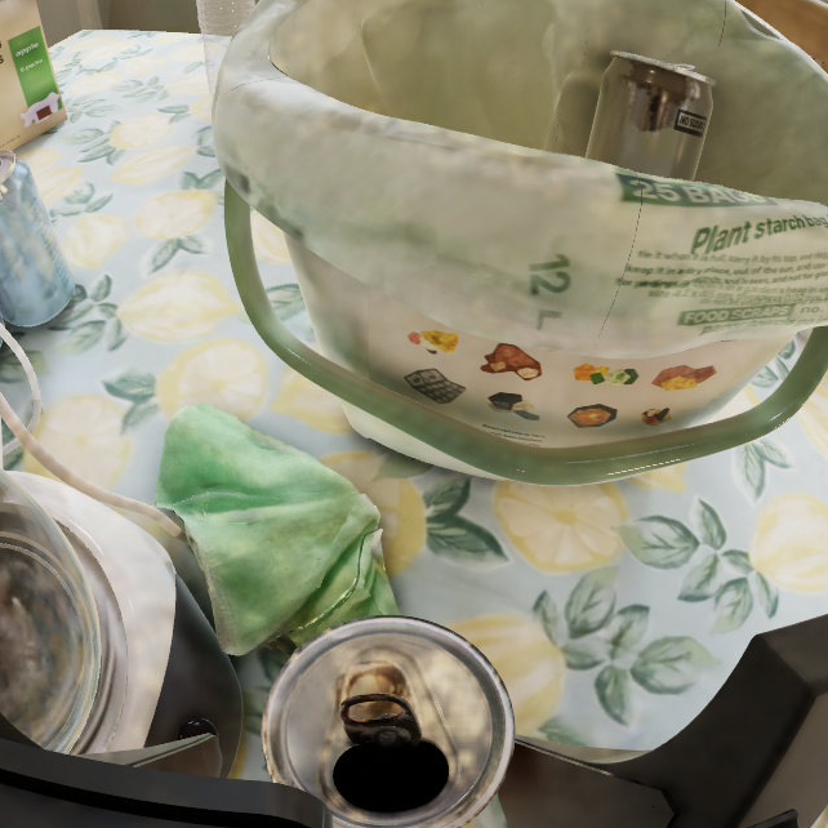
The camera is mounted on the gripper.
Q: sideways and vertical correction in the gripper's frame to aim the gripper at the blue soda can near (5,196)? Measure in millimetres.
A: 217 millimetres left and 163 millimetres up
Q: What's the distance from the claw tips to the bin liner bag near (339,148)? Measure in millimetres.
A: ~167 millimetres
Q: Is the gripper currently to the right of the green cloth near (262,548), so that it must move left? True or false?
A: True
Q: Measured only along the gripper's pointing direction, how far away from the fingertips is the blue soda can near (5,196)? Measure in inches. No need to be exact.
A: ~9 inches
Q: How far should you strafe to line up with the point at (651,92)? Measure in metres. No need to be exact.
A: 0.13 metres right
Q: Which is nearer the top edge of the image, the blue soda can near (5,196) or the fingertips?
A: The blue soda can near (5,196)
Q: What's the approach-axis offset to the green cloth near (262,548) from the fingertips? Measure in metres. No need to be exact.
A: ~0.11 metres
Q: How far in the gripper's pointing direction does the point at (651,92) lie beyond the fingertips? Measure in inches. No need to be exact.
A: ~5 inches
